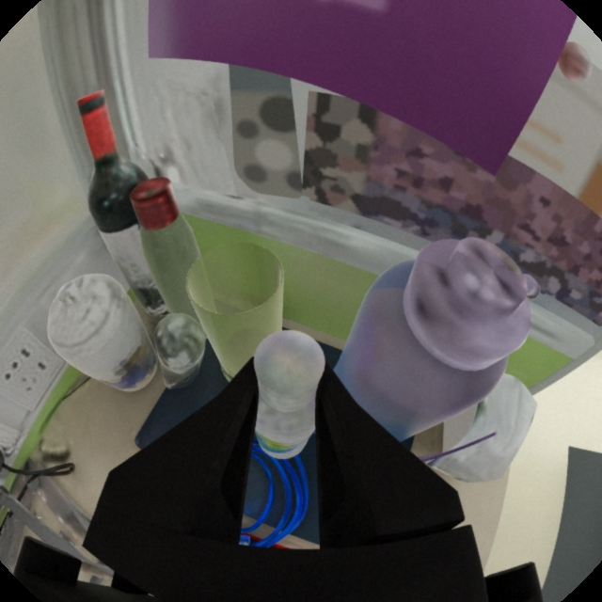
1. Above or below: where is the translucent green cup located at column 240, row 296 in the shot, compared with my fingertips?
In the shot, the translucent green cup located at column 240, row 296 is above the fingertips.
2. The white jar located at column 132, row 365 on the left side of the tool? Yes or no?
yes
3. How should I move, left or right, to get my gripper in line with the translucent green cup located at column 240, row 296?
In this image, the translucent green cup located at column 240, row 296 sits on the gripper's left.
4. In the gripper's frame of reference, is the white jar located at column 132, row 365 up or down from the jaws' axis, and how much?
The up/down offset of the white jar located at column 132, row 365 from the tool axis, in the end effector's frame, is 10.4 cm down.
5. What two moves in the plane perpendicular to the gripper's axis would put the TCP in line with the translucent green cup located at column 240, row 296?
To line the gripper up with the translucent green cup located at column 240, row 296 in its own frame, it should move 5.8 cm to the left and 5.6 cm down.
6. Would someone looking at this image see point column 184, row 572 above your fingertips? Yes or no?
No.
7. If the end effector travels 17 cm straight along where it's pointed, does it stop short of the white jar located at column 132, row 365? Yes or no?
no
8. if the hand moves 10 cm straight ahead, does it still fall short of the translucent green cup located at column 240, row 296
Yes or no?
yes
